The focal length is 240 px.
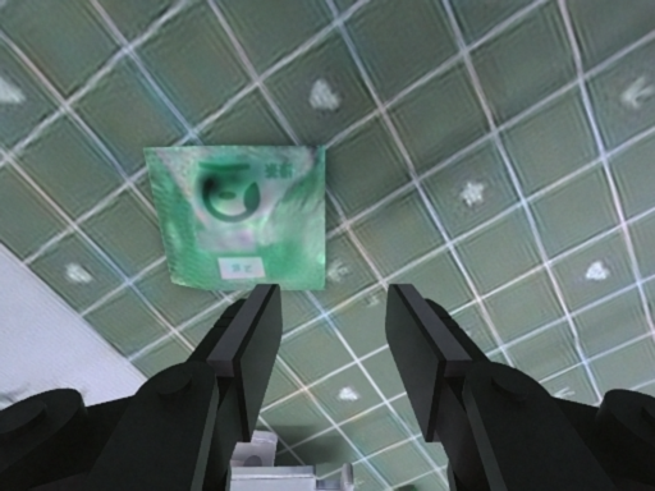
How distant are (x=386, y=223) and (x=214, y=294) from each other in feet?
0.412

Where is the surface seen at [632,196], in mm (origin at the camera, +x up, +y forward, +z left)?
(30, 150, -187)

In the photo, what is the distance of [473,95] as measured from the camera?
13.3cm

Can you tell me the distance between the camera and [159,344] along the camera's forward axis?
0.179m

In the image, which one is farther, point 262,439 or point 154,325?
point 262,439

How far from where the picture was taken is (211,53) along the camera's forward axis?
0.127 m

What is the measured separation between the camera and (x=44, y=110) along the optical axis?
134mm

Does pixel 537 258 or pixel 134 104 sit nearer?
pixel 134 104

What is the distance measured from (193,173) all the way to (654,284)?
12.21 inches

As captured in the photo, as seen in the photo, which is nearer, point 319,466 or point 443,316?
point 443,316

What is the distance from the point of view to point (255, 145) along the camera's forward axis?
0.140 meters

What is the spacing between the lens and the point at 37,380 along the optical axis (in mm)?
188

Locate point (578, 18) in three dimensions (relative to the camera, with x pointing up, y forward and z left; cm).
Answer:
(11.5, 12.3, -12.7)

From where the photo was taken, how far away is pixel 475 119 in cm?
13.7

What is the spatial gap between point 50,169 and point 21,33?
0.216ft

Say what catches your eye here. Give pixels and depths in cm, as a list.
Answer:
- green packet (243, 206): 14.4 cm

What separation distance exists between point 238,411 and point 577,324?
237mm

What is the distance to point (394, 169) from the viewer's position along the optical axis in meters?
0.144
